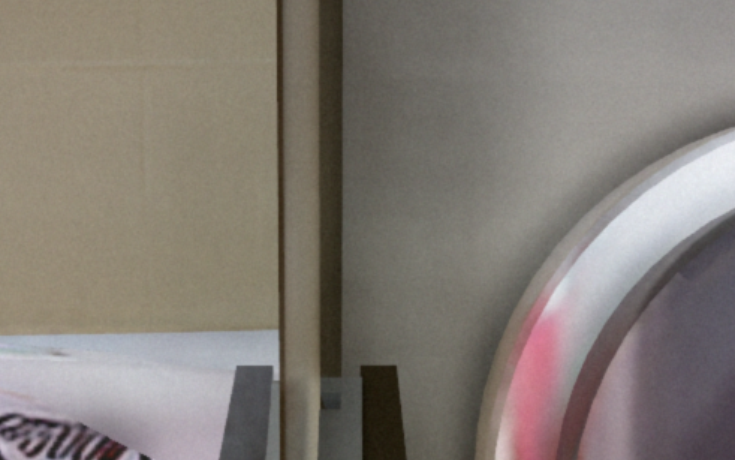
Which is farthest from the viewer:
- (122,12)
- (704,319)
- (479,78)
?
(122,12)

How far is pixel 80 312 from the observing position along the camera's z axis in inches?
10.90

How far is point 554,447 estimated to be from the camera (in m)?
0.122

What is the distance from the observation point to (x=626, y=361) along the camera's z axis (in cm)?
11.0

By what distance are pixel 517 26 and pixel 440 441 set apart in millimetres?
55

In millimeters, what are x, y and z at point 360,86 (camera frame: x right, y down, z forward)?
(-1, -18, 133)

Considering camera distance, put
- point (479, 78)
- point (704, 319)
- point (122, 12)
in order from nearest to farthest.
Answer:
point (704, 319)
point (479, 78)
point (122, 12)

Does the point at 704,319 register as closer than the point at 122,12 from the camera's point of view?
Yes

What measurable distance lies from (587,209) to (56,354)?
0.192 m

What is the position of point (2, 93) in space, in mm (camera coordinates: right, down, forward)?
(-94, -35, 272)

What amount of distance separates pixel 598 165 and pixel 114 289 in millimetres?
172

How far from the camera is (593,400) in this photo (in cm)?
11.1

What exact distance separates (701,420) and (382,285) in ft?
0.145

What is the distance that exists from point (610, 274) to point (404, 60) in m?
0.037

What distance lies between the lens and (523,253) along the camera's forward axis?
0.136m

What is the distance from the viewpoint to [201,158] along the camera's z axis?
27.3 cm

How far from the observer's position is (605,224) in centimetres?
12.2

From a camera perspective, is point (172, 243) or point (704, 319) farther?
point (172, 243)

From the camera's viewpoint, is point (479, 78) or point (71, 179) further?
point (71, 179)

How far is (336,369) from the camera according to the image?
14.2 cm

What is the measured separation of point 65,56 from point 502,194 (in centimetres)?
17.1

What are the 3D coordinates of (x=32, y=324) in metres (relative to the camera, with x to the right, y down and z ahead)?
(-0.089, 0.025, 0.277)

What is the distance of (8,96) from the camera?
272 mm
